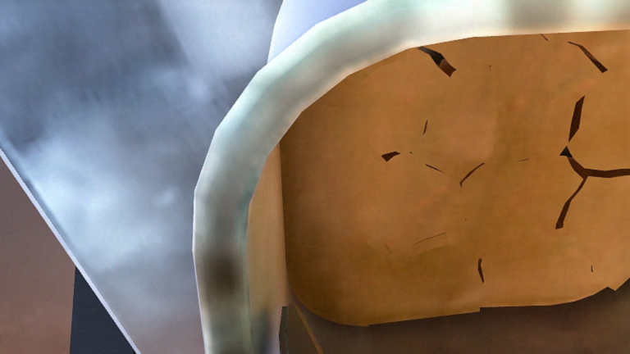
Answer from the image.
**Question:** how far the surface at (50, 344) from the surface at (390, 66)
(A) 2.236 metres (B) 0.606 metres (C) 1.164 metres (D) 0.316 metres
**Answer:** C

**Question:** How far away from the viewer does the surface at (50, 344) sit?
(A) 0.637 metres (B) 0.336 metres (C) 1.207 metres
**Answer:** C

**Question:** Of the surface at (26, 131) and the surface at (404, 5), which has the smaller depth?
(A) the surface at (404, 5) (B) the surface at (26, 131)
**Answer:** A

